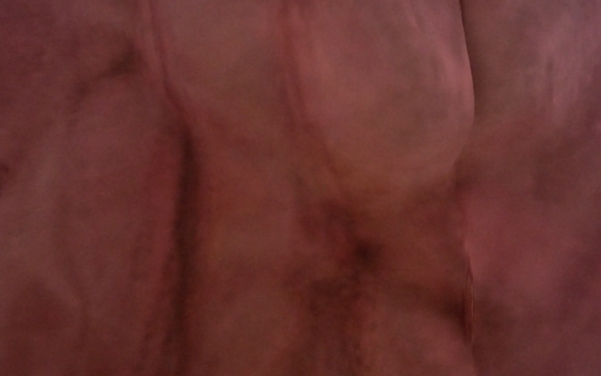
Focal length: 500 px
Q1. If you measured from the camera, would point [269, 39] or point [31, 4] be closer?
[A] point [31, 4] [B] point [269, 39]
A1. B

Q2. At what distance from the camera does point [487, 255] appear?
[A] 7.9 cm [B] 11.5 cm
A2. A

Q3. distance from camera to point [10, 361]?
[A] 33.2 cm [B] 3.9 cm [C] 8.0 cm [D] 16.3 cm
A3. C

